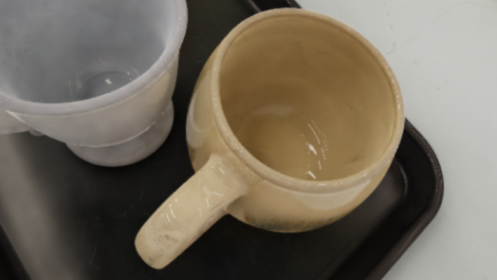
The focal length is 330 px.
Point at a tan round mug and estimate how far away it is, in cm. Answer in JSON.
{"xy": [319, 110], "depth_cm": 21.9}
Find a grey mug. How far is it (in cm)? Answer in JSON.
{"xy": [90, 87], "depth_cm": 18.9}
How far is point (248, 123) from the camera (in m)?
0.218
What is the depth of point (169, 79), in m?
0.144
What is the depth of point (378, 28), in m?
0.290
